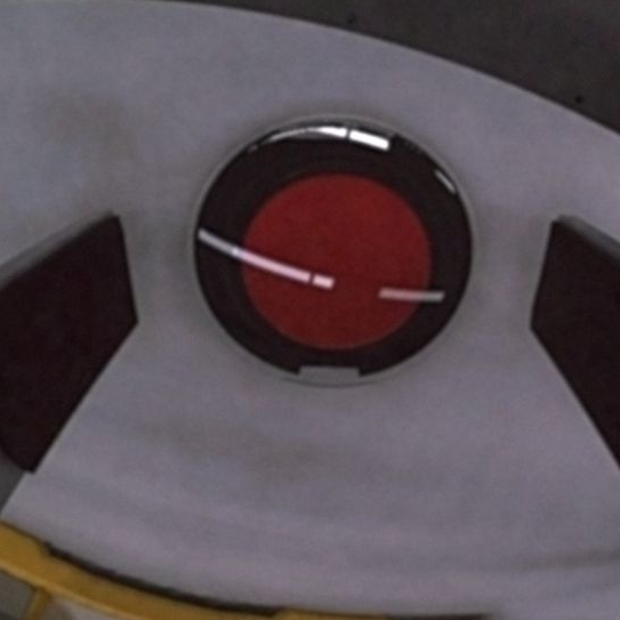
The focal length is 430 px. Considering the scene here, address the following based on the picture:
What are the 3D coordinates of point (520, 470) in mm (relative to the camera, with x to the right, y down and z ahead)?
(71, 56, 127)

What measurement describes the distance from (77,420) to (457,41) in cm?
41.6

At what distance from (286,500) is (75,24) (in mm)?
152

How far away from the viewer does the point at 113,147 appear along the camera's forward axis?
0.278ft

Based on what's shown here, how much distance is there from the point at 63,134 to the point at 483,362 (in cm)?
12.0

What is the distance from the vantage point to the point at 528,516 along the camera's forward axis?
141 mm

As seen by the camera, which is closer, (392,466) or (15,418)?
(15,418)

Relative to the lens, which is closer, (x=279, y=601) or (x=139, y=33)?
(x=139, y=33)

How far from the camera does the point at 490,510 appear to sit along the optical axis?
139 mm

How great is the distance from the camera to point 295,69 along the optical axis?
7.5 cm

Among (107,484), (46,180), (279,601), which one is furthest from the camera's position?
(279,601)

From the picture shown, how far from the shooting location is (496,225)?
0.09m

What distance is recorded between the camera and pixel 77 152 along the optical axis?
8.5 cm

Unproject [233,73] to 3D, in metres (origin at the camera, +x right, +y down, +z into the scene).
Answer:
(-0.016, -0.047, 0.076)

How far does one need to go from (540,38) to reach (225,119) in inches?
16.11

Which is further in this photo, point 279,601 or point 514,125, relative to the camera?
point 279,601

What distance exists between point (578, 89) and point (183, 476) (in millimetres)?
471

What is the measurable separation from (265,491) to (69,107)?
128mm

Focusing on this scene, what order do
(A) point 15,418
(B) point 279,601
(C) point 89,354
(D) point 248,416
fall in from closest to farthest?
(A) point 15,418 < (C) point 89,354 < (D) point 248,416 < (B) point 279,601

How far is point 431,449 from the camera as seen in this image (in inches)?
4.81

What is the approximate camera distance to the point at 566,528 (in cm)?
14.8

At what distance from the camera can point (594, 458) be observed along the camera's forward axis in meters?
0.12

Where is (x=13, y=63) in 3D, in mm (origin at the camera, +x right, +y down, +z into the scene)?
(-74, -58, 74)
